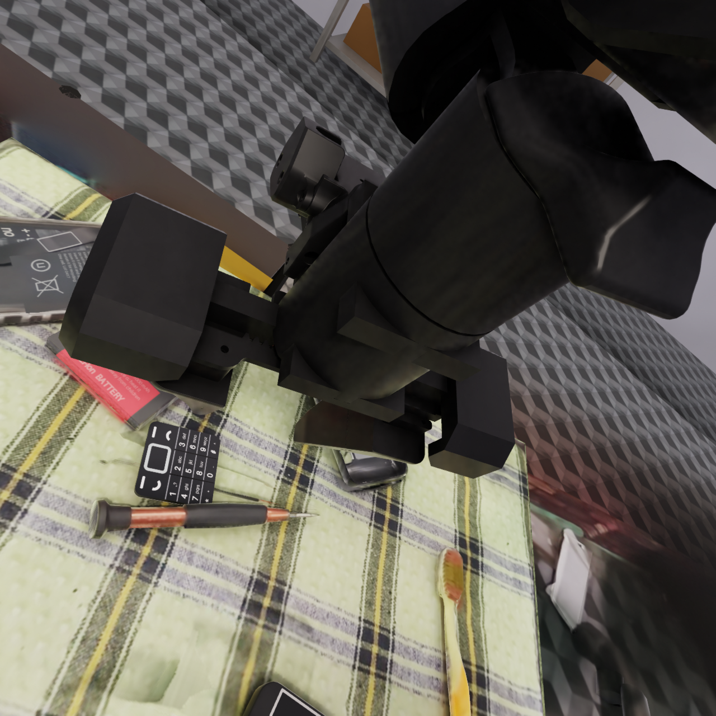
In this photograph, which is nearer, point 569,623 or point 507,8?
point 507,8

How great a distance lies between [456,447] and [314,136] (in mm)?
136

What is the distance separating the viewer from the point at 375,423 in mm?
235

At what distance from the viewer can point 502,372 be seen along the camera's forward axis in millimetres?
249

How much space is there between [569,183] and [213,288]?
119 millimetres

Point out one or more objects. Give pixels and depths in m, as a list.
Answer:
- black keypad (188,474): 0.299 m
- screwdriver (225,518): 0.288 m

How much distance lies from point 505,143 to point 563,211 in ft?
0.064

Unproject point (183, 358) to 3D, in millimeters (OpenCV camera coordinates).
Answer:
(-57, 0, 172)

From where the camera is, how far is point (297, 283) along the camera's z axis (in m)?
0.191

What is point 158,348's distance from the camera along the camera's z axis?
0.552 feet

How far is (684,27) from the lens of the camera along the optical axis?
0.078 meters

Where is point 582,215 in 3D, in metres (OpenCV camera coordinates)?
(0.044, -0.028, 0.103)

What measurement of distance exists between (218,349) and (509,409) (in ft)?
0.436

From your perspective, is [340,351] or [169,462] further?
[169,462]

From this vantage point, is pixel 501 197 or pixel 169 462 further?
pixel 169 462

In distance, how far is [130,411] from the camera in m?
0.297

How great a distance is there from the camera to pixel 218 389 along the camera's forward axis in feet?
0.658

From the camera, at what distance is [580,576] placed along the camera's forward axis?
1176 millimetres
